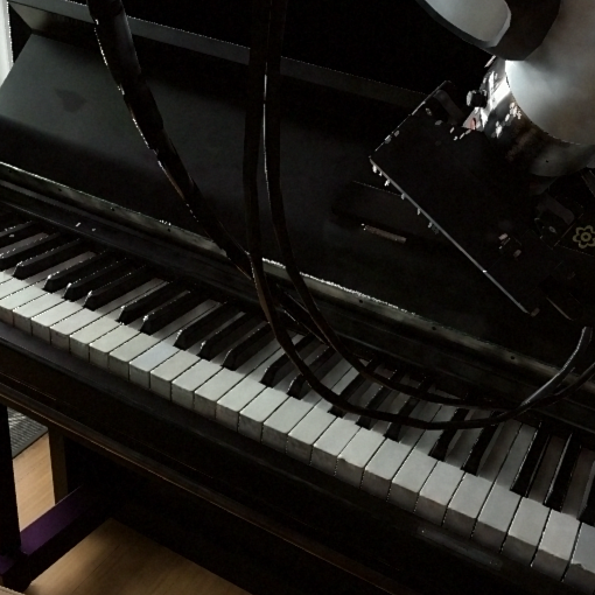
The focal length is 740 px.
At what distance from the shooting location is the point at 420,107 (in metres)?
0.545

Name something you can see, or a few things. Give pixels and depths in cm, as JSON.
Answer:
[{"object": "white key", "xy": [40, 333], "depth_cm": 71.9}]

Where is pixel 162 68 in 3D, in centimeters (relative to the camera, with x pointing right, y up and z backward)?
(-15.0, 25.6, -84.2)

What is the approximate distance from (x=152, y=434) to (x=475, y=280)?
0.322 metres

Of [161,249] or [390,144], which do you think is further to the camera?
[161,249]

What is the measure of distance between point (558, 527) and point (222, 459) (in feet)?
0.904

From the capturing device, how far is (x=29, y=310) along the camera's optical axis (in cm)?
72.8

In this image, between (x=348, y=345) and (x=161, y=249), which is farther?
(x=161, y=249)

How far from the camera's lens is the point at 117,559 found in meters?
1.382

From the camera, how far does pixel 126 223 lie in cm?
82.8

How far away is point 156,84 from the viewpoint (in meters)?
0.839

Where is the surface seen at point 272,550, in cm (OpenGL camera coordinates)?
(-4.5, -44.8, -129.5)

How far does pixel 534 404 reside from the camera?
1.406 feet

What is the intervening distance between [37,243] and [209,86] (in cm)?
25.5

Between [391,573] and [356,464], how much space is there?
9.1 cm

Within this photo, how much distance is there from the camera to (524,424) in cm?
66.4

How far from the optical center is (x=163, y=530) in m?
1.390

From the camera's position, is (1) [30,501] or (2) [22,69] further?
(1) [30,501]
